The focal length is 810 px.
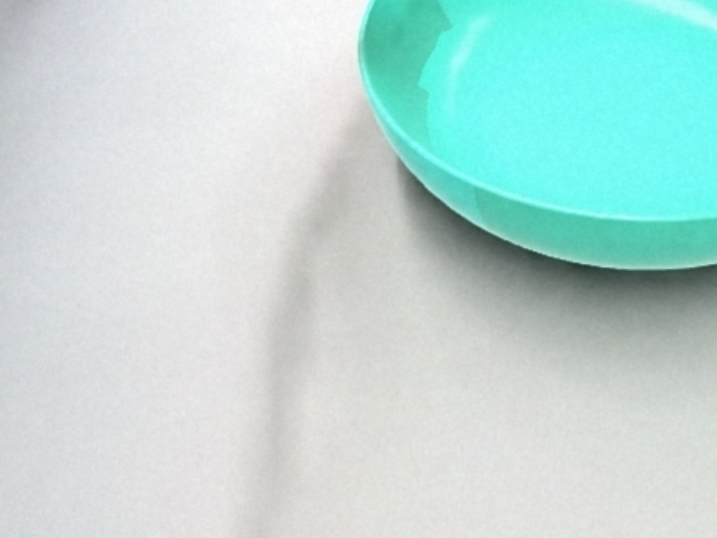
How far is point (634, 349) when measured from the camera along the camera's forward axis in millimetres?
192

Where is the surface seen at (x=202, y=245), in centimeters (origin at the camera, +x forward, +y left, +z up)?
(24.0, 4.4, 0.8)

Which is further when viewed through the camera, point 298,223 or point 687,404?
point 298,223

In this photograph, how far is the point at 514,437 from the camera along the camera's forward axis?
186 mm

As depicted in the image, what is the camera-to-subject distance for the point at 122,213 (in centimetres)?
25.4

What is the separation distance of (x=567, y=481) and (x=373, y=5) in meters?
0.137

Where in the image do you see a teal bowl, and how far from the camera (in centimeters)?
[573, 104], 24.0 centimeters

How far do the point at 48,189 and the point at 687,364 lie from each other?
0.197 metres

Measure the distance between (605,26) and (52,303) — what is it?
19.1cm

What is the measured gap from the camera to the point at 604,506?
17.3cm

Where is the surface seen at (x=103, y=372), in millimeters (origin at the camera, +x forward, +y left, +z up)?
(219, 64, -24)

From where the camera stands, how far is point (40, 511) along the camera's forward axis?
0.654 feet

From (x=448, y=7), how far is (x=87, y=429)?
16.2 centimetres

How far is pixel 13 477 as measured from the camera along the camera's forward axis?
0.676ft

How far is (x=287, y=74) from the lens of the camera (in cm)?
28.2

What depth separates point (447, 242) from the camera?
223 millimetres
